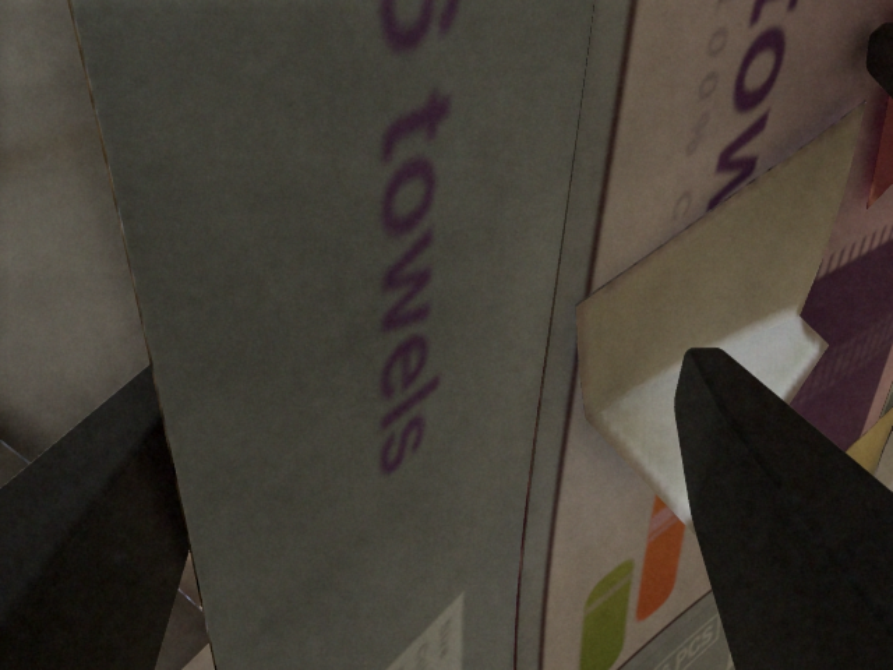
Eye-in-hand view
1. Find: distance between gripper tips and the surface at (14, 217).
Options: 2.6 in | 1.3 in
2.6 in
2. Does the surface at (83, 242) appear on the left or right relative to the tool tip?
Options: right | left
left
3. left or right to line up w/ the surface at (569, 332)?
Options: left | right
right
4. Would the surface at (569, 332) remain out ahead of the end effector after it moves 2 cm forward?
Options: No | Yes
Yes
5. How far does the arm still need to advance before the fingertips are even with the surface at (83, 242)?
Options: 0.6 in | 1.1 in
1.1 in
